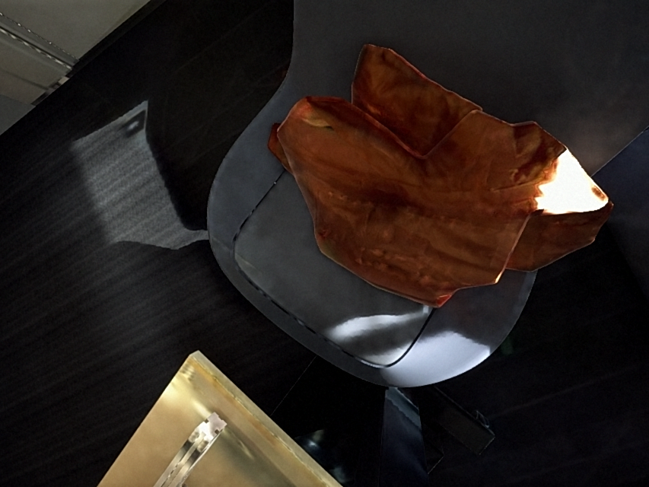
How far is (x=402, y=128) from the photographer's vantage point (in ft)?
1.71

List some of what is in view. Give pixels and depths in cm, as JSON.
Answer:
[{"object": "orange-brown cloth", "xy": [402, 218], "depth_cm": 56.6}]

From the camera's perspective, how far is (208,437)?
0.34m

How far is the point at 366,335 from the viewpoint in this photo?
708mm

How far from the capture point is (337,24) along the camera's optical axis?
0.55 m

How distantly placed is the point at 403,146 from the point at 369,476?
46.9 cm

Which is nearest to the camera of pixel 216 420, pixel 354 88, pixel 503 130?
pixel 216 420

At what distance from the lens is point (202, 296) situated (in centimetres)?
122.0

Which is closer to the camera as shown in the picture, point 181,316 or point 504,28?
point 504,28

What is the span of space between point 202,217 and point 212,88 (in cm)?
48.8

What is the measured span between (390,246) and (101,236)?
1.27 metres

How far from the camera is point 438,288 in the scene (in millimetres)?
603

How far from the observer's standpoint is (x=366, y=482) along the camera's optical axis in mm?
461

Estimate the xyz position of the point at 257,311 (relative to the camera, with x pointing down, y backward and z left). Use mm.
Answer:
(244, -1170, 242)

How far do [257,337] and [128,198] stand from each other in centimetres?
77.2

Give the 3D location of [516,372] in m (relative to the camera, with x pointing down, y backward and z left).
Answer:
(0.376, -0.985, -0.555)

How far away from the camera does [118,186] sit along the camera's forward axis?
131.8 centimetres

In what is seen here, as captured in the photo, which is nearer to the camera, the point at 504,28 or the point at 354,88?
the point at 504,28
